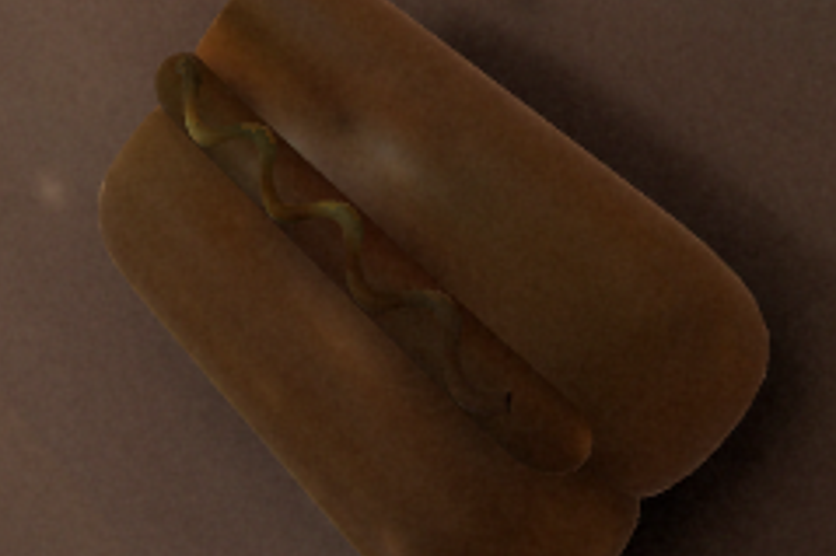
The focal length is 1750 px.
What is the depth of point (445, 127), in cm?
19.9
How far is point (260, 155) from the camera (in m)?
0.214
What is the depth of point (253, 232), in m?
0.214
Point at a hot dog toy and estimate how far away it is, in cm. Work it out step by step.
Location: (463, 407)
Opposite edges: (269, 447), (552, 126)
Apparent span = sqrt((552 - 269)^2 + (447 - 126)^2) = 428 px
Real span ≈ 4.8 cm
Depth = focal length * real span / apparent span = 1750 * 4.8 / 428 = 19.6 cm
